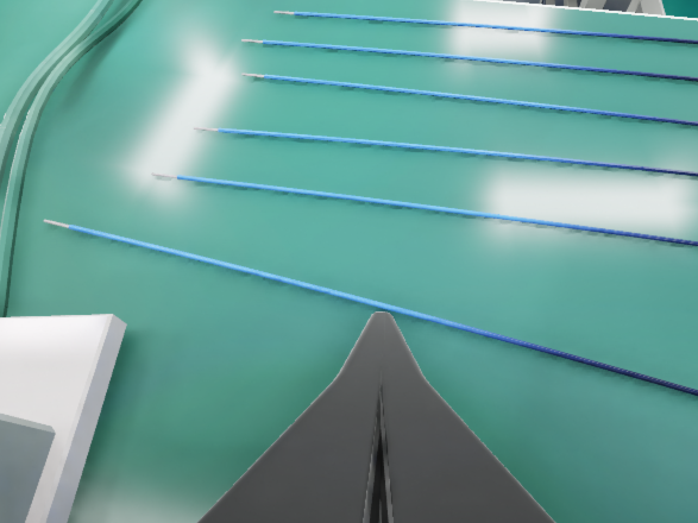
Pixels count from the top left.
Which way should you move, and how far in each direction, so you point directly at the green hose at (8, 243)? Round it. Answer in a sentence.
The alignment correction needed for the green hose at (8, 243) in the gripper's own frame is 12 cm to the left and 0 cm up.
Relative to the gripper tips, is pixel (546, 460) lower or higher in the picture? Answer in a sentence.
In the picture, pixel (546, 460) appears lower than the gripper tips.
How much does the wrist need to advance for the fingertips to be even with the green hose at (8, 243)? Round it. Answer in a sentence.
For the fingertips to be even with the green hose at (8, 243), the arm must advance 3 cm.
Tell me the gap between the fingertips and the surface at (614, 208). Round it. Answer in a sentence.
From the end effector fingertips to the surface at (614, 208) it is 9 cm.
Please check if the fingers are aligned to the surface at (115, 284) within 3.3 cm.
No
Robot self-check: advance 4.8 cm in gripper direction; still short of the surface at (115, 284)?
No
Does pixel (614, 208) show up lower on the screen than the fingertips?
No.
